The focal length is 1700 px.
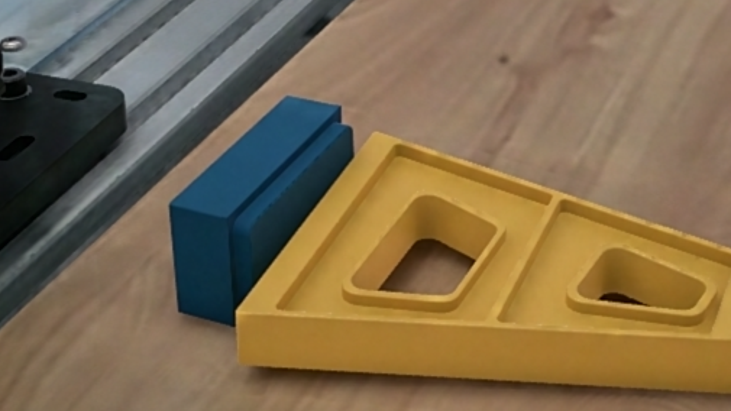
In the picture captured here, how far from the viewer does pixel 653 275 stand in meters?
0.419

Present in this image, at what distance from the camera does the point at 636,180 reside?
485 mm

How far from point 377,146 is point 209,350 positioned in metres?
0.082

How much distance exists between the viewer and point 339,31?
0.584 m

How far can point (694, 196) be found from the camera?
47.6 cm

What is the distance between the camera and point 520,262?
415mm

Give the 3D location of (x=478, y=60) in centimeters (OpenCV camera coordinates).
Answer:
(3.7, -4.8, 55.9)

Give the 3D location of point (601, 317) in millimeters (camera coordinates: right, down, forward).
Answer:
(56, 26, 402)

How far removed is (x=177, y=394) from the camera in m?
0.402

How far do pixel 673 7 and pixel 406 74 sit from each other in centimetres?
10.5

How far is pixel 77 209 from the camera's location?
48.0 centimetres

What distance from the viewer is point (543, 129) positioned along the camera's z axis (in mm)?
515

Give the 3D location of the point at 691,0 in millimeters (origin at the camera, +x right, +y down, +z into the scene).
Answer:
(114, -71, 596)

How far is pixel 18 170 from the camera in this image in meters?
0.477
